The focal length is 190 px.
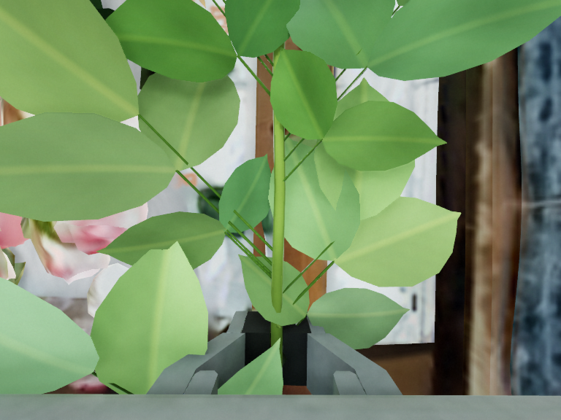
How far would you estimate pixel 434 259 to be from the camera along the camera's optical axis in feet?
0.21

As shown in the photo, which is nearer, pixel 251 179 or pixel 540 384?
pixel 251 179

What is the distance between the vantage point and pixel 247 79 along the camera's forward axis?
0.20 meters

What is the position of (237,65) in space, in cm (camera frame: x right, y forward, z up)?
(-4.5, 20.4, 15.2)

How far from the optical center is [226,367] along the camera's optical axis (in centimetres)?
5.7

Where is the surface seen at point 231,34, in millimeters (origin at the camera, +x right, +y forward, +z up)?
(-16, 64, 58)

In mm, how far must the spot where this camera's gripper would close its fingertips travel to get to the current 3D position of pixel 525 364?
174

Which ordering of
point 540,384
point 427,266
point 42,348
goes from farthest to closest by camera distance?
point 540,384, point 427,266, point 42,348

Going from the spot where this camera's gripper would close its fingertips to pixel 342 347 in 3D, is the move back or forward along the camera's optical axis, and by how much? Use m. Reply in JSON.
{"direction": "back", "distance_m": 0.027}

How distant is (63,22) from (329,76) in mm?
69

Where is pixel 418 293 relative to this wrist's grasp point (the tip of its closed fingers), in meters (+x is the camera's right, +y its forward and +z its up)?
(0.147, 0.120, -0.038)

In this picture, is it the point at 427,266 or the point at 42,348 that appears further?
the point at 427,266

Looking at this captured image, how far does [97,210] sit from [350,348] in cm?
7.7

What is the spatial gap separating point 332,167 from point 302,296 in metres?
0.05

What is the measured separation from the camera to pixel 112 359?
5.1 cm

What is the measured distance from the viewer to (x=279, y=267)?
0.220 ft

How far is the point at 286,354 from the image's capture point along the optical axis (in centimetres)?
6.6

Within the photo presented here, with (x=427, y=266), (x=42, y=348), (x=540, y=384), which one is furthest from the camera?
(x=540, y=384)

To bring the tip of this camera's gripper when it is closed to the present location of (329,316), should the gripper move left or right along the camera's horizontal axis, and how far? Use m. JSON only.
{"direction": "right", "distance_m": 0.019}

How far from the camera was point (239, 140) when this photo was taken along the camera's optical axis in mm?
204

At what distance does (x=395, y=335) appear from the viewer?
0.21 meters

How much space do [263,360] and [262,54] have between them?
0.10 meters

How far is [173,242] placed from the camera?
58 millimetres

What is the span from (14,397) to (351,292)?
77 millimetres

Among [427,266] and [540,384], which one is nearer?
[427,266]

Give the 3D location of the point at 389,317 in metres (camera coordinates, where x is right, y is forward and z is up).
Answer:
(0.038, 0.069, -0.038)

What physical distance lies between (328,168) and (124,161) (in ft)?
0.20
